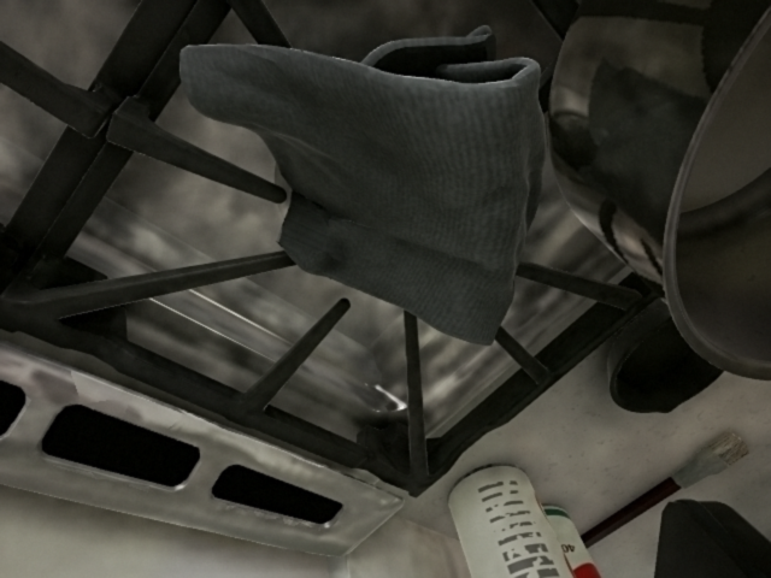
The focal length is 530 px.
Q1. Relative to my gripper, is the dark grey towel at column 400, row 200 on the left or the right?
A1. Right

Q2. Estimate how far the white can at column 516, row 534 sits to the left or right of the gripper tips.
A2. 108 mm right

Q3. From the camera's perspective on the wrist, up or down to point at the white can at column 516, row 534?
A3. Down

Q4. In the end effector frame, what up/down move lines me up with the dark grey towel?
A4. 43 mm up

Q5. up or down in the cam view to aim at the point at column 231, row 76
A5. Up

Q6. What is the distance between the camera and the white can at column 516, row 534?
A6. Roughly 387 mm

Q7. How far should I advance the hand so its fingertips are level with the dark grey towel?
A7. Roughly 122 mm

